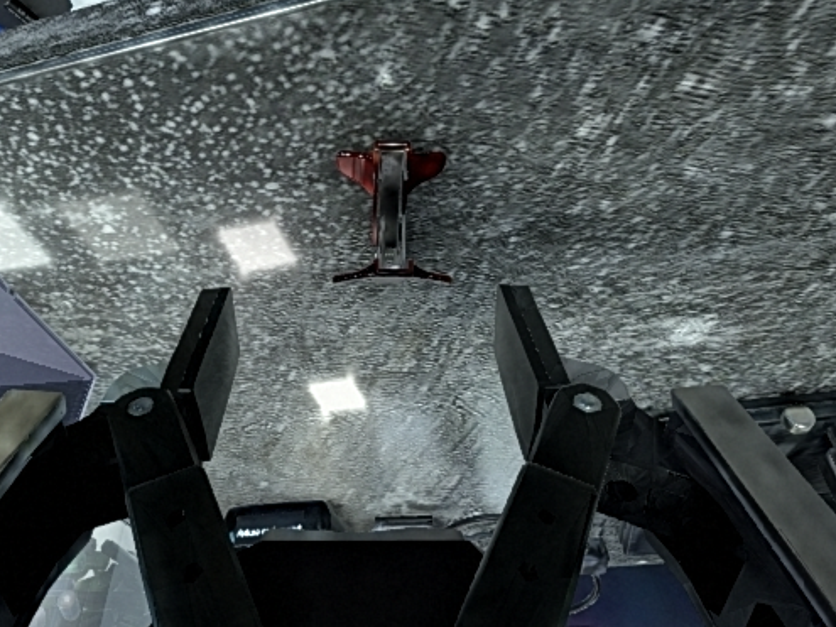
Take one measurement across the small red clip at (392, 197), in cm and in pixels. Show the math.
Real size ≈ 4.9 cm
Endpoints: (392, 140), (392, 283)
Apparent size = 283 - 140 = 143 px
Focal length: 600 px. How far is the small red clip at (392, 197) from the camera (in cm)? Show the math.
Distance from the camera = focal length · real size / apparent size = 600 · 4.9 / 143 = 20.6 cm
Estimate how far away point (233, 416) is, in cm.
34.9
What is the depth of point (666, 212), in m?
0.22
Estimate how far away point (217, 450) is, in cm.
38.5
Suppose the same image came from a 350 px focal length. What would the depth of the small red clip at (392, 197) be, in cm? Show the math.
Distance from the camera = focal length · real size / apparent size = 350 · 4.9 / 143 = 12.0 cm
